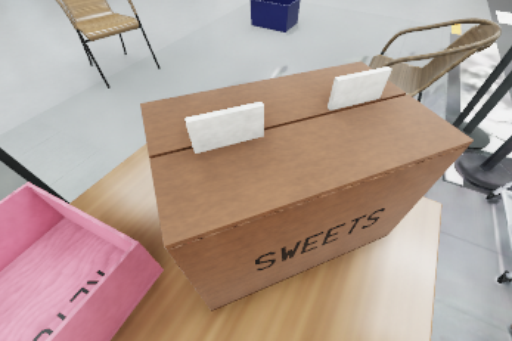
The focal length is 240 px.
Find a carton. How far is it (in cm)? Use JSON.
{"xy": [254, 145], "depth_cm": 13.3}
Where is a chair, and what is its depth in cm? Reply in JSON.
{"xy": [469, 47], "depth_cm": 110.4}
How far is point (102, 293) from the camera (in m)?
0.152
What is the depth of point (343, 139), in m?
0.138
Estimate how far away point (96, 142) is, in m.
1.635
